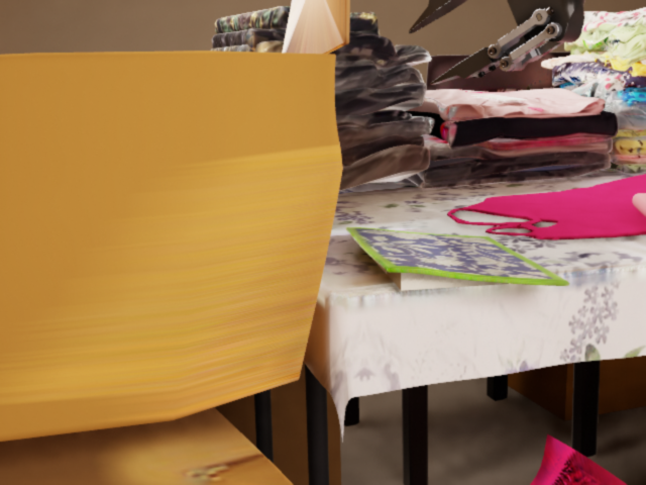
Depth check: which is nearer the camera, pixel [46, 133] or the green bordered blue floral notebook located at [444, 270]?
Pixel [46, 133].
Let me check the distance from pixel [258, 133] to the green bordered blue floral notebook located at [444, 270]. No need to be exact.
19 centimetres.
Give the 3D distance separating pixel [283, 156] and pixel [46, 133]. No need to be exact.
18 centimetres.
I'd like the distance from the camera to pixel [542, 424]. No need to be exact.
223 centimetres.
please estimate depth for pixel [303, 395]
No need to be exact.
177 centimetres.
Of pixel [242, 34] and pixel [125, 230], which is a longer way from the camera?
Pixel [242, 34].
